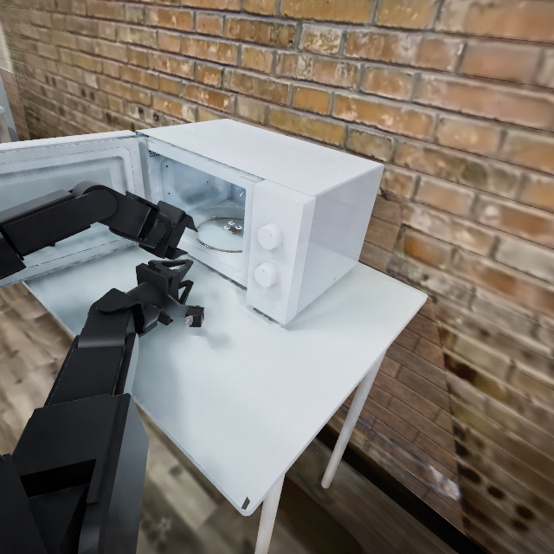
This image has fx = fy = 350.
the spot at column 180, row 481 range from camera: 113 centimetres.
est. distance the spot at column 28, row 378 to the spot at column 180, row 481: 75 centimetres.
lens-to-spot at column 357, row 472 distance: 121 centimetres.
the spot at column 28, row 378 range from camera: 138 centimetres.
